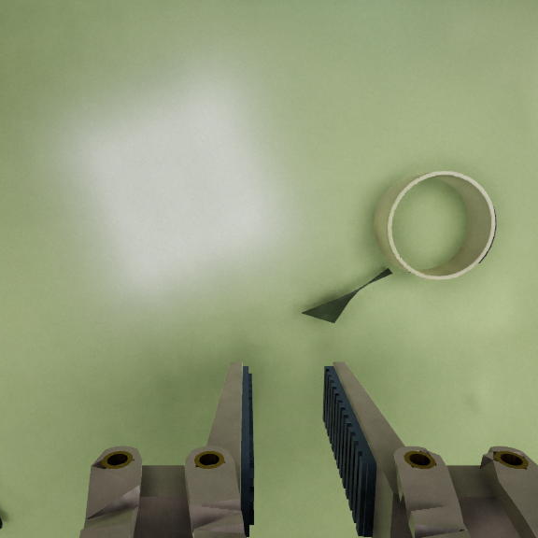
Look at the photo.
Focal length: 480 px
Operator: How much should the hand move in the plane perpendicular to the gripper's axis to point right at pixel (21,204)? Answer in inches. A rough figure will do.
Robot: left by 4in / up by 2in
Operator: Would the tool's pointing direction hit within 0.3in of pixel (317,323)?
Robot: no
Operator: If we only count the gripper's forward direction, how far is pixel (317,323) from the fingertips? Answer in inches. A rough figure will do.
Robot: 2in
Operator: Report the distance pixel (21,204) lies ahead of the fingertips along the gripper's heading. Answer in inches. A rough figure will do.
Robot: 2in
